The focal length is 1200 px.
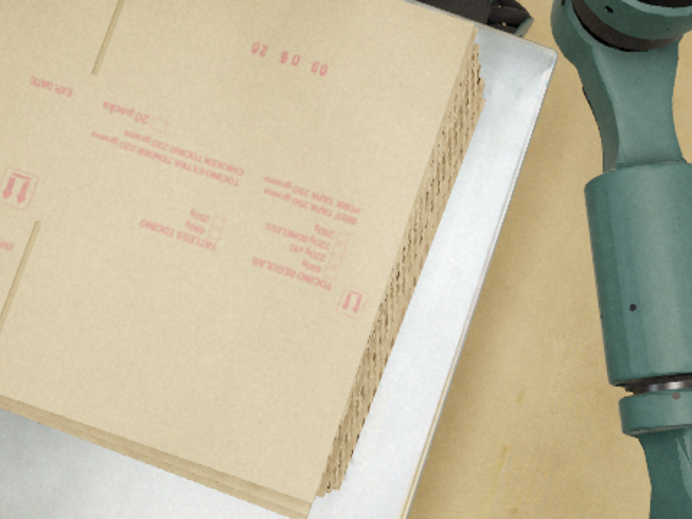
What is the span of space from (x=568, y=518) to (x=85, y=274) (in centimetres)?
108.0

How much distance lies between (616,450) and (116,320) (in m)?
1.083

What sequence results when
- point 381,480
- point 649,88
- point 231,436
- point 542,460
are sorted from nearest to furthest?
1. point 649,88
2. point 231,436
3. point 381,480
4. point 542,460

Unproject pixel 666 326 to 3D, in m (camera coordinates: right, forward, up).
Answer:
(0.164, 0.613, -0.034)

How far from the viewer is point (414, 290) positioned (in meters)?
1.035

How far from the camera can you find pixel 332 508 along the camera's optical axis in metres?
1.019

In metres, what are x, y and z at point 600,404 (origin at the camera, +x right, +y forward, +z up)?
(0.374, 1.758, -0.213)

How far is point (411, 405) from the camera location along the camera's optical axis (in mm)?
1030

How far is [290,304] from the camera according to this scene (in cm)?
84.9

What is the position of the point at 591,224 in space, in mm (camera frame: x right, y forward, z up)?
(134, 653, 19)

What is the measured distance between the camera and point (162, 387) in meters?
0.844

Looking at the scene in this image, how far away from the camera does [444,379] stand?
103.3 cm

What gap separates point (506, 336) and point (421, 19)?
960 mm

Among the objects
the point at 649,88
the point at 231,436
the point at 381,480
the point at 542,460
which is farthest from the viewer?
the point at 542,460

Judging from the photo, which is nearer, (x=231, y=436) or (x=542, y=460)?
(x=231, y=436)

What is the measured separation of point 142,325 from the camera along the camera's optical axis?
0.850m

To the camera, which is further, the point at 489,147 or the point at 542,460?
the point at 542,460

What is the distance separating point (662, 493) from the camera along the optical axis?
62.2 cm

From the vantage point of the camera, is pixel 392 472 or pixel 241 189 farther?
pixel 392 472

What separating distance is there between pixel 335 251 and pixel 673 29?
320mm

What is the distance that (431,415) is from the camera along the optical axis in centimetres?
102.9

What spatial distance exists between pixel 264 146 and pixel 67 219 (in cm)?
15.2

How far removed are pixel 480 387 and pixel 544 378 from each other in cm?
9.5
